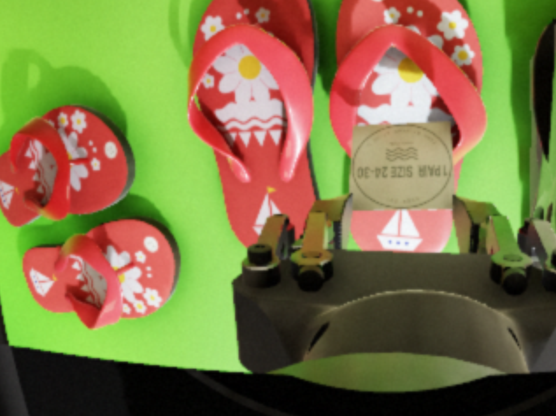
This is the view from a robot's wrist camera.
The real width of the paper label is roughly 5 cm.
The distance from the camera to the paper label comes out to 25 cm.
